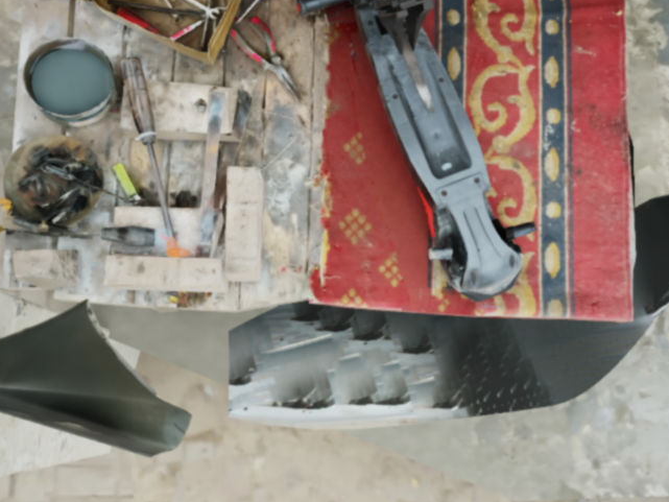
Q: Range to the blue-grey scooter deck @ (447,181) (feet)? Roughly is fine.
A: 4ft
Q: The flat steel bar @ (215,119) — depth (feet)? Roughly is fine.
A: 4ft
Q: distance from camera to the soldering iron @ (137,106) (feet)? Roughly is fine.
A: 4ft
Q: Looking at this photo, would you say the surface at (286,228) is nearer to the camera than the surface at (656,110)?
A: yes
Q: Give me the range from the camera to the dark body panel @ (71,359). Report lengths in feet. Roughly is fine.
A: 4ft
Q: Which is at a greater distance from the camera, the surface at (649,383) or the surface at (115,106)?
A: the surface at (649,383)
